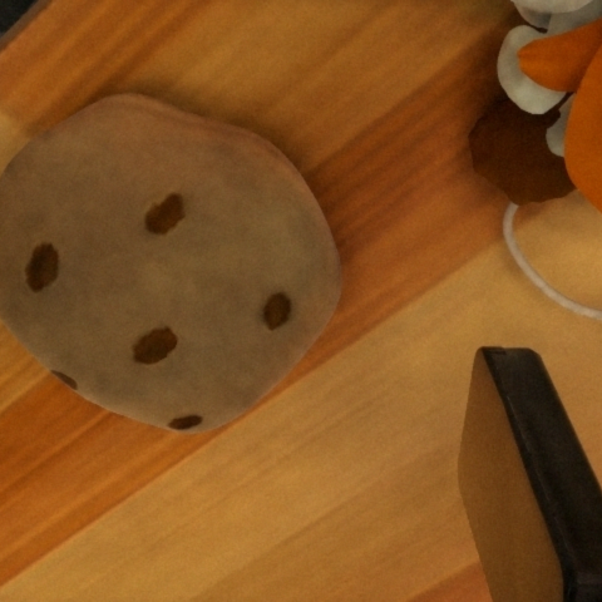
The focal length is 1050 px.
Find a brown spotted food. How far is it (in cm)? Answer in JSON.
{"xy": [133, 216], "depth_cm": 13.7}
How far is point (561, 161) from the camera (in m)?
0.15
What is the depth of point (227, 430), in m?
0.20
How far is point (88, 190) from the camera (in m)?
0.14
